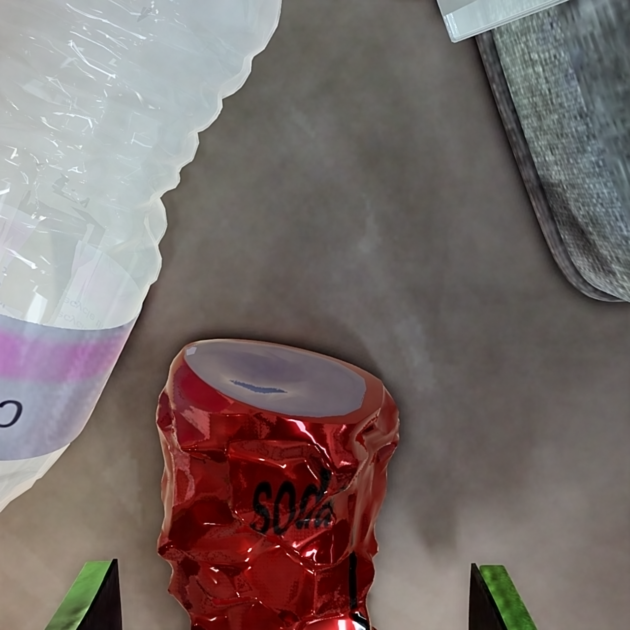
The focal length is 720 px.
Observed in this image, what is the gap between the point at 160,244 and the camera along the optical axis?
0.179m

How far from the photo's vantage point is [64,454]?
196 mm

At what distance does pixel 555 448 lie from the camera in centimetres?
19.6

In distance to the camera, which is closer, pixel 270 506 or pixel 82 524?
pixel 270 506

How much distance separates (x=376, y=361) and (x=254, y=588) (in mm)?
63

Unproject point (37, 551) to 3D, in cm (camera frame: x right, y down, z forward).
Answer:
(-7.9, 6.7, 20.5)

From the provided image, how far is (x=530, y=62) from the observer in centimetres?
14.6

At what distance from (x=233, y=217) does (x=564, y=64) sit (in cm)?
8.2

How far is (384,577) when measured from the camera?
0.208 metres

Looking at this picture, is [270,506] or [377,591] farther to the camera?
[377,591]

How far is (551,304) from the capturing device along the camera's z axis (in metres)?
0.183

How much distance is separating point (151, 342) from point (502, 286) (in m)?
0.091

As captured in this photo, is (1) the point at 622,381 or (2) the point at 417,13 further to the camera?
(1) the point at 622,381

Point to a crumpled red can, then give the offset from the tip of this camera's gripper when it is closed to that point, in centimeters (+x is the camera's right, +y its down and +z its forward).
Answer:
[297,426], offset (0.1, -4.7, -4.8)

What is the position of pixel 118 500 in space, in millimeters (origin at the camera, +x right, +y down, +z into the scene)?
(-54, 51, 200)

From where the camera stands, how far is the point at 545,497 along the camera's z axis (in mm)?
200

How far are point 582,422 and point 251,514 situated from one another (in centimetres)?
9.6

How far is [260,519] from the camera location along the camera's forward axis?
0.150m
